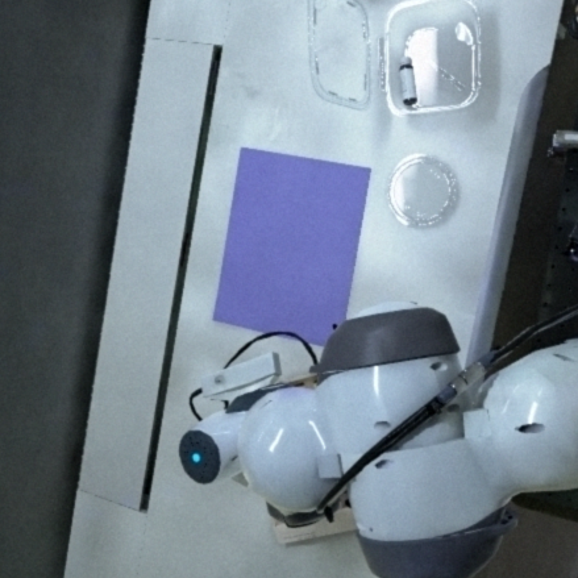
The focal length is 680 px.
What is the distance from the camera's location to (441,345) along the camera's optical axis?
0.496 meters

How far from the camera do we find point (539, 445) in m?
0.451

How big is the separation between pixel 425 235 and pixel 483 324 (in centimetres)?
18.0

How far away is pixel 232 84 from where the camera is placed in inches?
49.91

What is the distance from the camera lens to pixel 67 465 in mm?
1446

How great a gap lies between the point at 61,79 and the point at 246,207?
1.275 feet

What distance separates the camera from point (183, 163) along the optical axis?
1313 millimetres

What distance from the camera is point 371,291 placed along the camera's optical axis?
1180mm

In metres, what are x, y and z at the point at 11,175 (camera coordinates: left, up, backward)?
(0.459, 0.188, -1.146)

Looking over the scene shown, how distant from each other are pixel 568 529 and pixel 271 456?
4.931ft

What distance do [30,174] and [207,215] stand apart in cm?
31.3

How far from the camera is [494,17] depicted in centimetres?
108.4

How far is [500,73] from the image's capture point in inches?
42.67

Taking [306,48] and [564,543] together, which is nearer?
[306,48]

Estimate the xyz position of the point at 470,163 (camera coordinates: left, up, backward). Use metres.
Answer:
(-0.302, 0.208, -1.108)

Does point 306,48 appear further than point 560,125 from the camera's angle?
No

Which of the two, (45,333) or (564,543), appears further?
(564,543)
